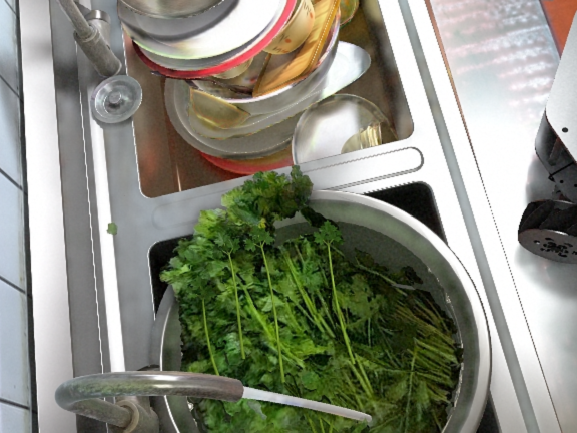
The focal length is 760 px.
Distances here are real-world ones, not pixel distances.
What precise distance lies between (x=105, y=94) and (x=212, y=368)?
1.560ft

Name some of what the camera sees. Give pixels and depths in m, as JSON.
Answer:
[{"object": "steel sink strainer plug", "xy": [111, 104], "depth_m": 1.199}, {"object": "steel faucet", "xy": [103, 56], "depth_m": 1.173}, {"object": "metal faucet spout", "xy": [86, 403], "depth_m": 0.799}]

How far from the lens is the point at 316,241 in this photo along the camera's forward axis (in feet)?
3.412

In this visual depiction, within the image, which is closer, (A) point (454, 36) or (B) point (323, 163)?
(B) point (323, 163)

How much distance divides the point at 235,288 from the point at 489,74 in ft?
4.324

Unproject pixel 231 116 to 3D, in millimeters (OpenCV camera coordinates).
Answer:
(-92, -163, 1243)

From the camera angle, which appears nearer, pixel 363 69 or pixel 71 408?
pixel 71 408

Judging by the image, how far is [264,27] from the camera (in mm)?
1226

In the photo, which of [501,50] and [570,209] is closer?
[570,209]

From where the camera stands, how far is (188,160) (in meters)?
1.409

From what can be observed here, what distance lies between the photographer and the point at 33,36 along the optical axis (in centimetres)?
111.4

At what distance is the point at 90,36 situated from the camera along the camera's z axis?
1.137 m

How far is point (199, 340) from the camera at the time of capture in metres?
1.041

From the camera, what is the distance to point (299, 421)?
3.390ft

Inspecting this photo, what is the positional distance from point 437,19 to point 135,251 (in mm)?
1380

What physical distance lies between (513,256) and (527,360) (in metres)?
0.959

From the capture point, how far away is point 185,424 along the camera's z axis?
3.286 ft

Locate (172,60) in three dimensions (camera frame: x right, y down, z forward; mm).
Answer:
(-192, -259, 1261)
